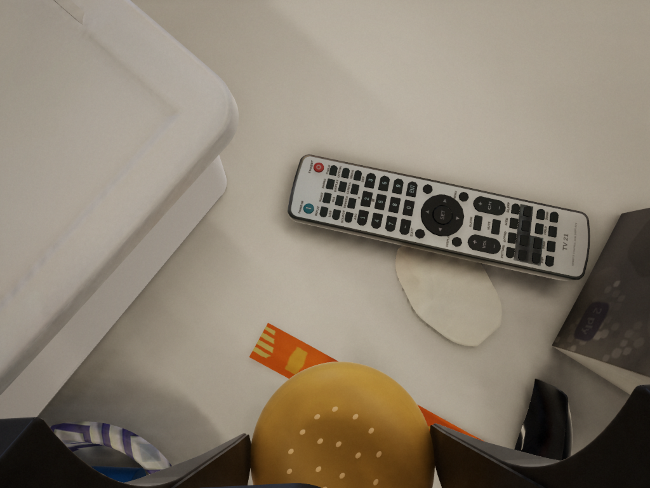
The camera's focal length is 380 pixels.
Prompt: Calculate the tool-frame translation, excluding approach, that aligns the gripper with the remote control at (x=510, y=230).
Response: right 4.9 in and up 1.2 in

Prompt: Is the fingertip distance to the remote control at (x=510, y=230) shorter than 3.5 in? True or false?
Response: false

